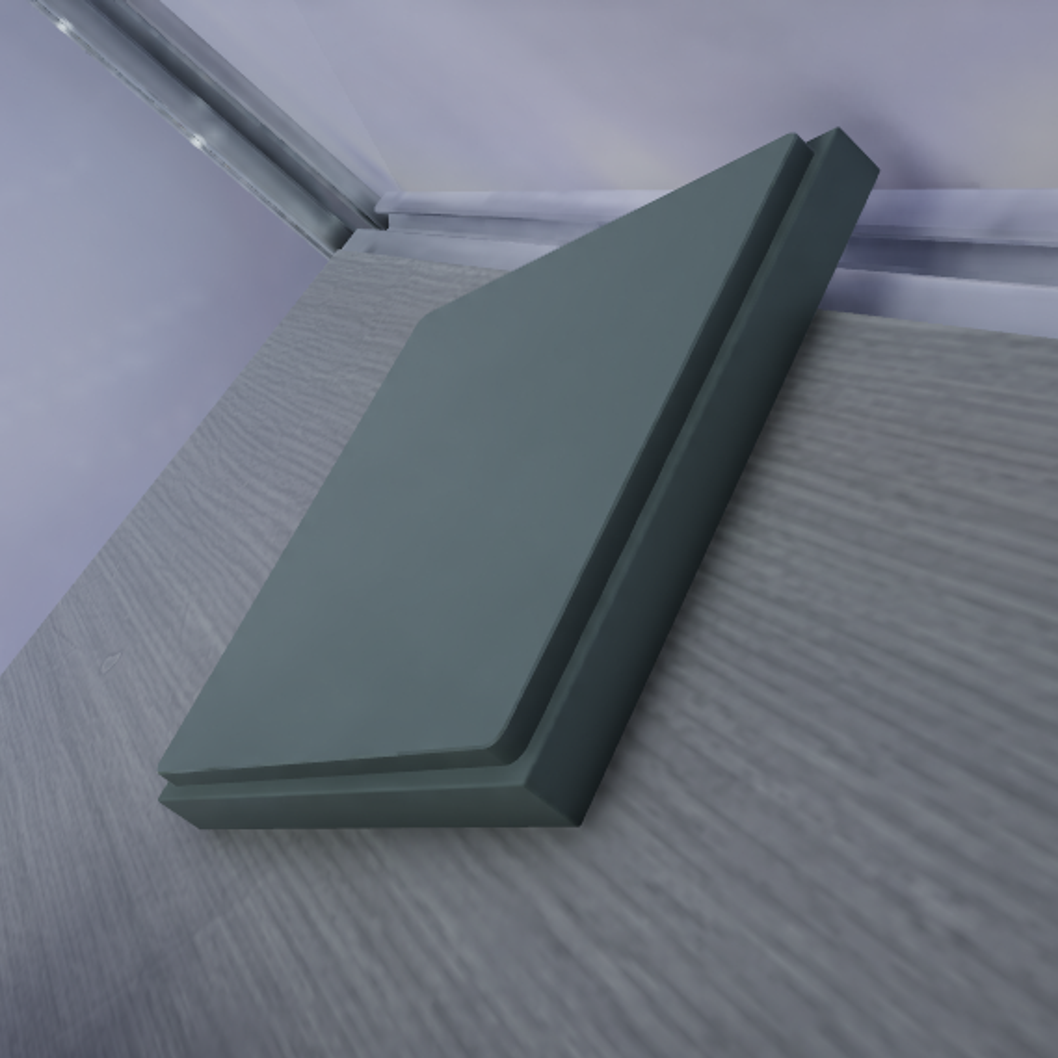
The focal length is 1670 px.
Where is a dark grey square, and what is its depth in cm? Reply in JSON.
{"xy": [568, 579], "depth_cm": 24.5}
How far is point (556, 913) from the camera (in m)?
0.225
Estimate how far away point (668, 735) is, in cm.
23.0
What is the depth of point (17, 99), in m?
0.618
